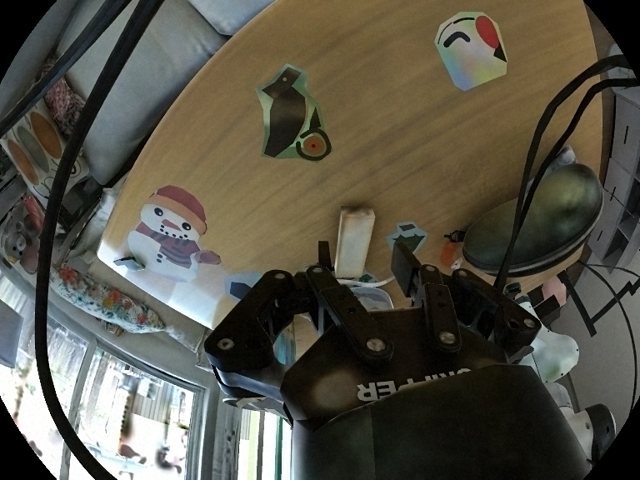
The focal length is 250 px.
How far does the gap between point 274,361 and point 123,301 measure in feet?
4.119

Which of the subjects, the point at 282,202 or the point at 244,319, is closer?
the point at 244,319

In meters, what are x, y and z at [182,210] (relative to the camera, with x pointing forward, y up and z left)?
(0.194, 0.026, 0.123)

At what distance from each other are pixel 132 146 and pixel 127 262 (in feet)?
2.255

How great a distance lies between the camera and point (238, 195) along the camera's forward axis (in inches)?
7.37

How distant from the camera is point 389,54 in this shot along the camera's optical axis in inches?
4.58

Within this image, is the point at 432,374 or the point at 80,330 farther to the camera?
the point at 80,330

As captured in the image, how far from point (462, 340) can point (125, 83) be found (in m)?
0.896

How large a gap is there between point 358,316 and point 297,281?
0.152 ft

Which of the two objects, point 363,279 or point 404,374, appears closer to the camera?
point 404,374

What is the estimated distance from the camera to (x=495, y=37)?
0.095 m

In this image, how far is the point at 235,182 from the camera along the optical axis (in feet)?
0.588

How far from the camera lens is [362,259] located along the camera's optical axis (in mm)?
220

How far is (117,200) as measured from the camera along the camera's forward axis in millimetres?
181

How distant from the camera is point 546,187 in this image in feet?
0.455

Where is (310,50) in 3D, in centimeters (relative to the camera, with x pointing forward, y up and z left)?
(11.6, 11.3, 0.6)

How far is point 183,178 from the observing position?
6.82 inches
